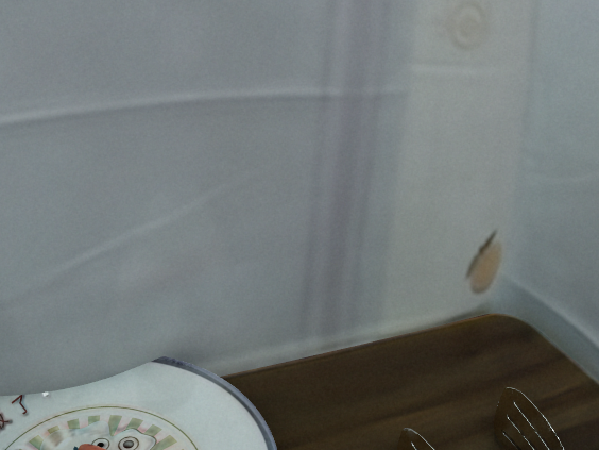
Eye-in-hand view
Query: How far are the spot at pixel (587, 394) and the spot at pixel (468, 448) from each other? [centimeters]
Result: 10.2 cm
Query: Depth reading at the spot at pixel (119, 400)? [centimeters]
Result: 31.6 cm
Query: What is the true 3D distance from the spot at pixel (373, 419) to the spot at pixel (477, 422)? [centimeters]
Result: 6.2 cm
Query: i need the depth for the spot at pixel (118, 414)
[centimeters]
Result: 30.8 cm
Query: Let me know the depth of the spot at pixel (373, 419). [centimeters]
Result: 32.2 cm
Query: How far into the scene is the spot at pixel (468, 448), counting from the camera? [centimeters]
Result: 29.8 cm
